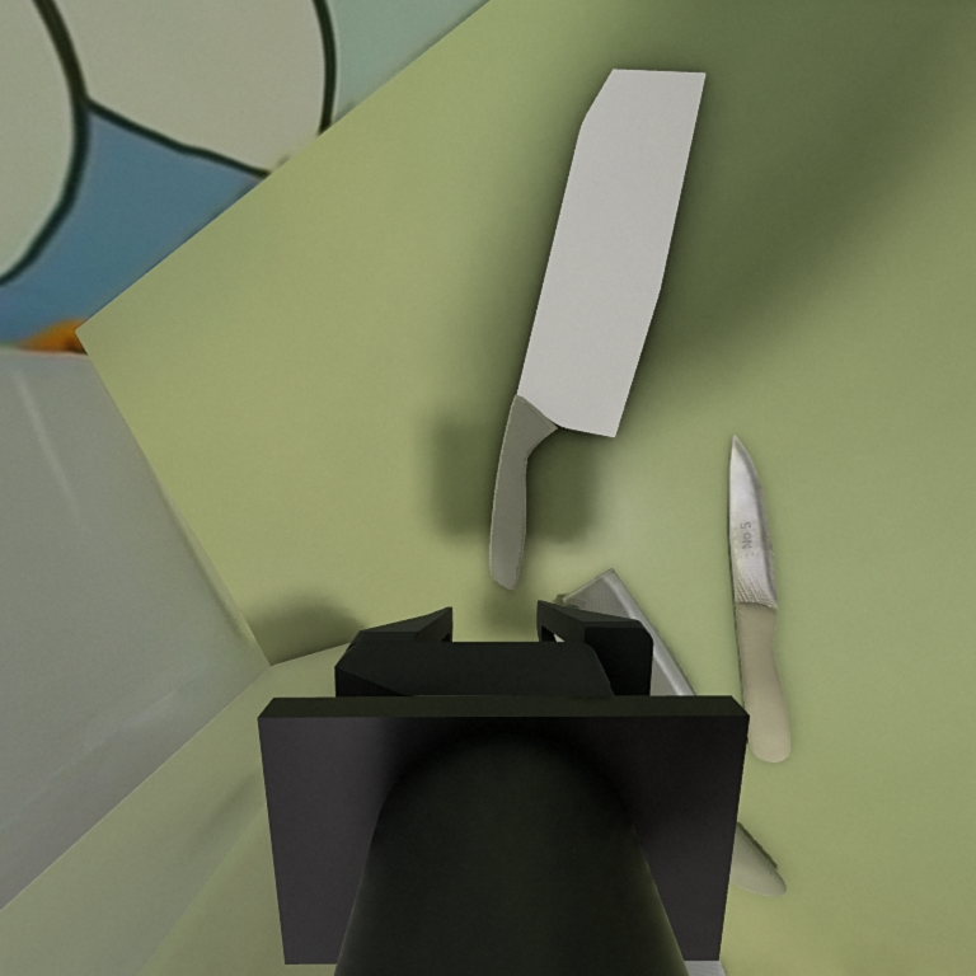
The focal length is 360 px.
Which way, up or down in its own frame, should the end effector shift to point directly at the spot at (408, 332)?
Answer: up
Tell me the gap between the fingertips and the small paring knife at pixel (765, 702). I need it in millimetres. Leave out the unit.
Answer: 205
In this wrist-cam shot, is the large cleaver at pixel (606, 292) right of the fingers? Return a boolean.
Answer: True
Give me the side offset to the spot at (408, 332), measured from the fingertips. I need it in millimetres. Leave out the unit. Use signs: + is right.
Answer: -57
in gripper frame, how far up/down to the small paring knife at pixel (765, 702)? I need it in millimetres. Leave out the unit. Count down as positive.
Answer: 85
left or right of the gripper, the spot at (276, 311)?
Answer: left
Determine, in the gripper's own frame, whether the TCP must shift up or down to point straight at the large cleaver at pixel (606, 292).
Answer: up
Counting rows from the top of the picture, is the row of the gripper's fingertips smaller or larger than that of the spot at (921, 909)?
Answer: Smaller
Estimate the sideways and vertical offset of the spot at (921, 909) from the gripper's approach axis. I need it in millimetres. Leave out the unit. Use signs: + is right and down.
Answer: (310, 250)
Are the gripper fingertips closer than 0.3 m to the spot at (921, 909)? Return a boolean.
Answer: False
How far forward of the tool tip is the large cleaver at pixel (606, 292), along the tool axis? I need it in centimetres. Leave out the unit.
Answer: 5.3
